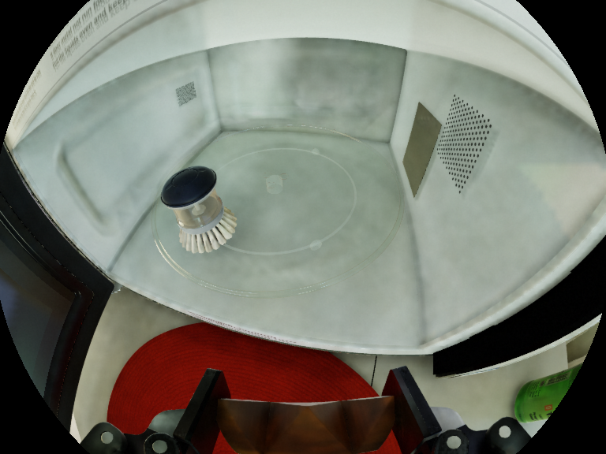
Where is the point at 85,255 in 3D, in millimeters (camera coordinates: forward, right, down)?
(188, -303, 40)

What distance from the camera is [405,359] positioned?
20.0 centimetres

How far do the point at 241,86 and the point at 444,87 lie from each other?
1.304 ft

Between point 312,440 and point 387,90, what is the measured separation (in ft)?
1.57

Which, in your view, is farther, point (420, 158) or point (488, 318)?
point (420, 158)

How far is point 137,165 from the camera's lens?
0.26 metres

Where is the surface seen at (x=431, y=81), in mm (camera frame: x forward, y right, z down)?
(196, 164, -187)

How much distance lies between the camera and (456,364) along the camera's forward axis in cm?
12.9

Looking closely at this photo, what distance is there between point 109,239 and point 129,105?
19.8 cm

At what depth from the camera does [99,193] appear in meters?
0.20

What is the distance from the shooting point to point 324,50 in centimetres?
30.4

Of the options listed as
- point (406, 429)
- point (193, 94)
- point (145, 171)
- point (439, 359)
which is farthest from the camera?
point (193, 94)

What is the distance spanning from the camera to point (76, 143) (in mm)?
141

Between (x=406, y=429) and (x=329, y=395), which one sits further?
(x=329, y=395)

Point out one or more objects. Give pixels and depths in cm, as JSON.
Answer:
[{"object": "scrub brush", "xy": [198, 228], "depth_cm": 18.9}]

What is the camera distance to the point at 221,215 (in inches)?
8.08

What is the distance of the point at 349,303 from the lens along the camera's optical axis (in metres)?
0.20

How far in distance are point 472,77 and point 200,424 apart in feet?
0.90
